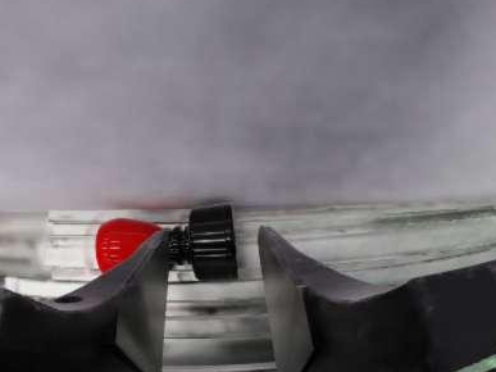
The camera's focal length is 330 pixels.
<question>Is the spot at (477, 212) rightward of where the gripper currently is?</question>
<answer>yes</answer>
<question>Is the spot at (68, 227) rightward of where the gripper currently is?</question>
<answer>no</answer>
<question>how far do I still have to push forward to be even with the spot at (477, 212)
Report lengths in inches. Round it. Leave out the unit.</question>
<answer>1</answer>
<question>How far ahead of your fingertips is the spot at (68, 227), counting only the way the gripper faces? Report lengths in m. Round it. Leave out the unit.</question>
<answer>0.04</answer>
